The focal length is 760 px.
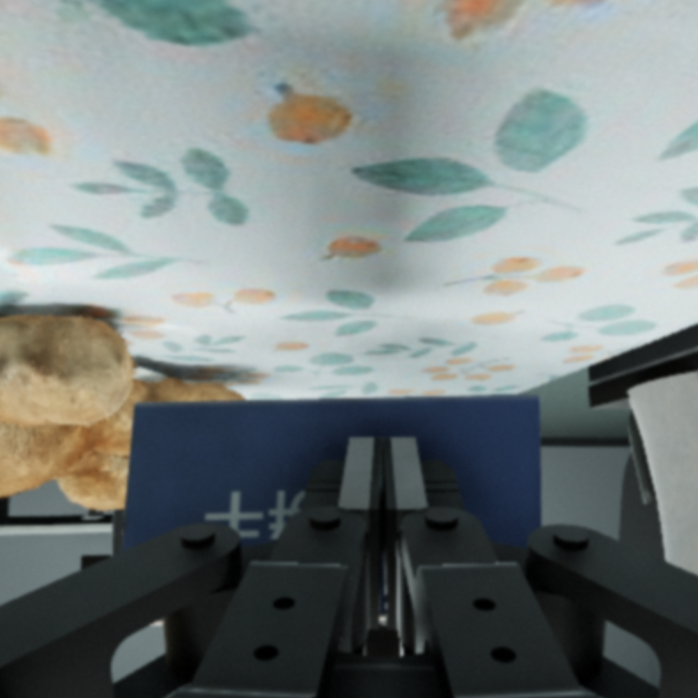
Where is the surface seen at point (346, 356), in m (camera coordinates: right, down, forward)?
(-0.002, 0.006, 0.504)

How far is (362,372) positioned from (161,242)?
0.264 m

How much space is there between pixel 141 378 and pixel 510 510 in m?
0.379

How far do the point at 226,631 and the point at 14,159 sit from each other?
20.8 cm

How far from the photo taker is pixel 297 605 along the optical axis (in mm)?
83

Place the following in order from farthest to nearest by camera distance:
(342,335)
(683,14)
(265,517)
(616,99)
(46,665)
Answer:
(342,335), (616,99), (683,14), (265,517), (46,665)

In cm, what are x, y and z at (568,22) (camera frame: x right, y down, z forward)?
(5.3, -7.8, 18.5)

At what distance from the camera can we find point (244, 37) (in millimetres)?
188

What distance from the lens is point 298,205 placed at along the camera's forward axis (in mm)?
279

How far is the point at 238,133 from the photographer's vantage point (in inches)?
9.07

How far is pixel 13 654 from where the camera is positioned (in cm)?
8.3

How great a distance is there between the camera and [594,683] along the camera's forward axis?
0.346 feet

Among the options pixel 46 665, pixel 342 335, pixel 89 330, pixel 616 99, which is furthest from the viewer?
pixel 342 335

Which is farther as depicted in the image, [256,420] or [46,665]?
[256,420]

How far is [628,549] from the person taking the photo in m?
0.104

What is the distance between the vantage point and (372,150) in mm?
242

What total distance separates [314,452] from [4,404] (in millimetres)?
274

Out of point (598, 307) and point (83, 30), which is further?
point (598, 307)

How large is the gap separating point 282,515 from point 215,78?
0.384ft

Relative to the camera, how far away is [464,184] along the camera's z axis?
26.6 centimetres

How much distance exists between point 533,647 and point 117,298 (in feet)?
1.097

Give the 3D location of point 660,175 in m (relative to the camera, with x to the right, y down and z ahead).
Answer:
(0.107, -0.060, 0.263)

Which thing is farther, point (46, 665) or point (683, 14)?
point (683, 14)
